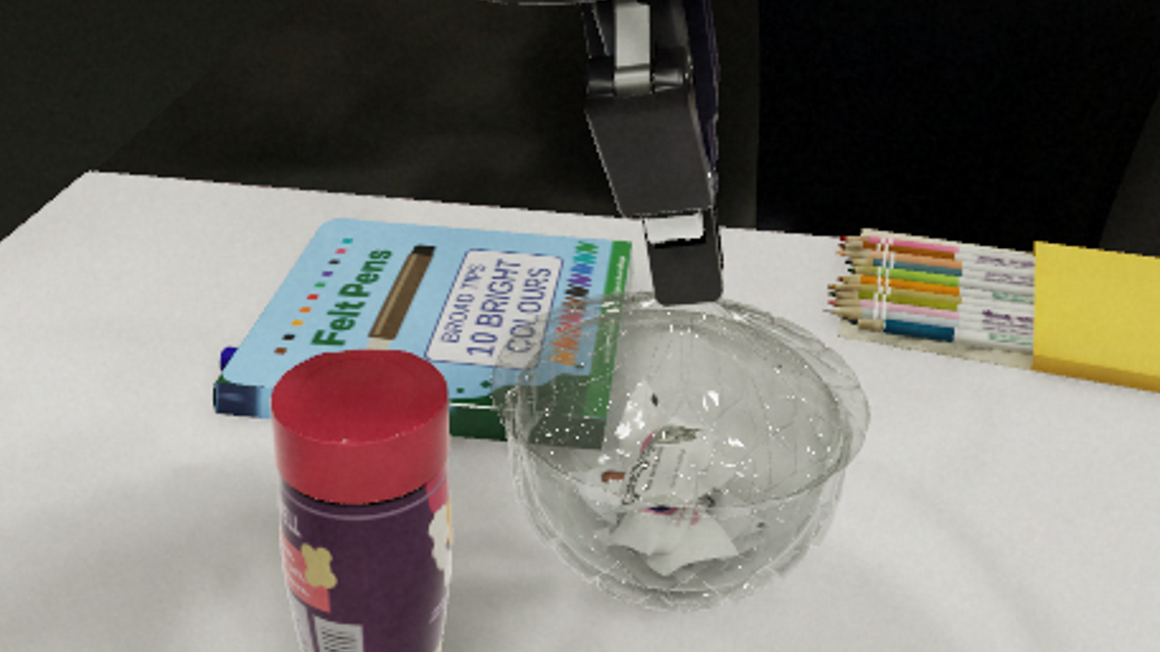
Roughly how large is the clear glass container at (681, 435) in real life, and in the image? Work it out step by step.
Actual size ≈ 12.4 cm
Opposite edges: (490, 386), (870, 415)
Size in the image = √((870 - 490)² + (415 - 386)²) = 381 px
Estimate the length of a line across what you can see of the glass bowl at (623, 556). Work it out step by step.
Actual size ≈ 9.9 cm
Opposite edges: (525, 515), (817, 545)
Size in the image = √((817 - 525)² + (545 - 515)²) = 294 px
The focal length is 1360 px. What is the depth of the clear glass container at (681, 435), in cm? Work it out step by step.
Distance = focal length × actual size / size in the image = 1360 × 12.4 / 381 = 44.3 cm
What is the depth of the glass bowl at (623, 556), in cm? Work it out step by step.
Distance = focal length × actual size / size in the image = 1360 × 9.9 / 294 = 45.8 cm
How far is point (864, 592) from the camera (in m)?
0.48
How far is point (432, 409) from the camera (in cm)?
37.2
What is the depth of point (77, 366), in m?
0.62
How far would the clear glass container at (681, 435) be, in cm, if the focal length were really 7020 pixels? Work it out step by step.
Distance = focal length × actual size / size in the image = 7020 × 12.4 / 381 = 228.5 cm
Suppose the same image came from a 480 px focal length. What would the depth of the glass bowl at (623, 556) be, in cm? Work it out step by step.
Distance = focal length × actual size / size in the image = 480 × 9.9 / 294 = 16.2 cm
